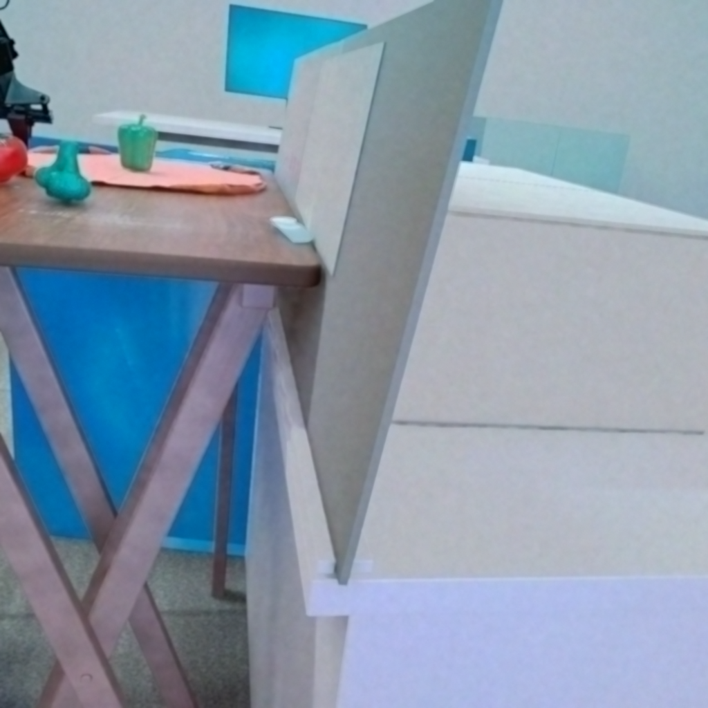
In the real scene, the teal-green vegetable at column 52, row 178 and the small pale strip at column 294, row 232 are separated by 210 mm, point to point.
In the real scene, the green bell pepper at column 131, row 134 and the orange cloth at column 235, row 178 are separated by 142 mm, point to point.
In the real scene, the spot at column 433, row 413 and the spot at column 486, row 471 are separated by 72 mm, point to point.
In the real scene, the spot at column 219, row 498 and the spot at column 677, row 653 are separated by 885 mm, point to point.
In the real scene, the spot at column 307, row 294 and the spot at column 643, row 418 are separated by 295 mm, point to point.
